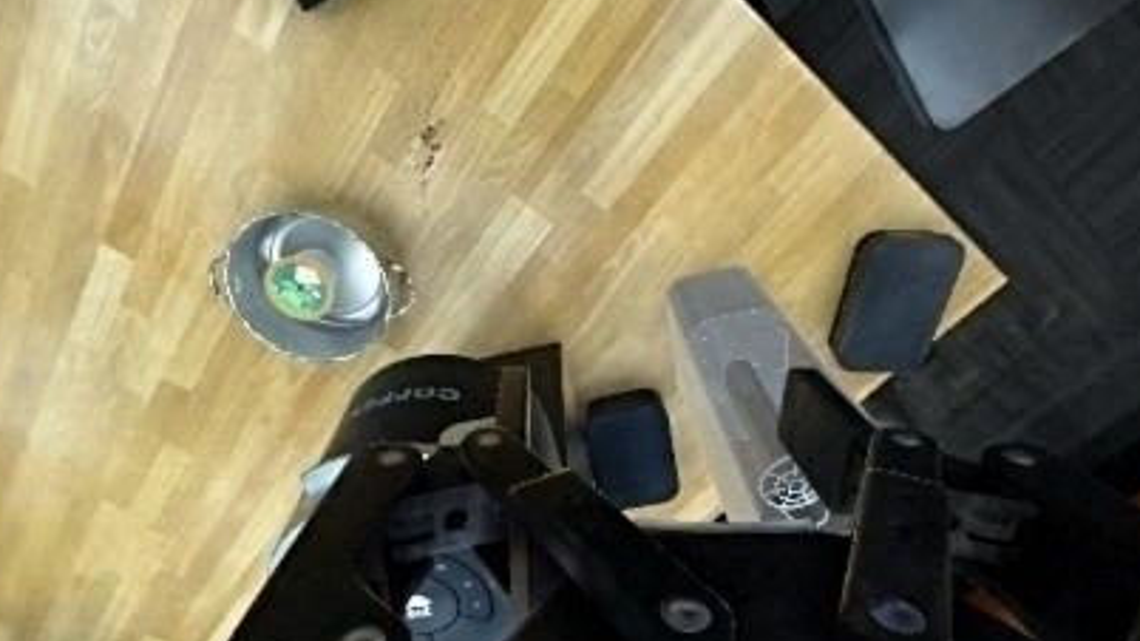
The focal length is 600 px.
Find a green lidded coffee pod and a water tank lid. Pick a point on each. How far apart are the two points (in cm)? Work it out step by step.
Green lidded coffee pod: at (290, 285), depth ≈ 45.6 cm
Water tank lid: at (900, 273), depth ≈ 47.3 cm
Offset in the image plane ≈ 47.3 cm
Depth offset = 47.3 − 45.6 = 1.7 cm
Distance = √(offset in the image plane² + depth offset²) = √(47.3² + 1.7²) = 47.3 cm
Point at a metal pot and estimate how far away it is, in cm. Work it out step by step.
Position in the image: (242, 262)
Edge pixels: (256, 337), (372, 221)
Span in pixels = √((372 − 256)² + (337 − 221)²) = 164 px
Real span ≈ 12.8 cm
Distance from the camera = focal length × real span / span in pixels = 600 × 12.8 / 164 = 46.8 cm
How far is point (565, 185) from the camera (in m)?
0.463
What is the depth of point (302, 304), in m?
0.464
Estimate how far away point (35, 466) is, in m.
0.604
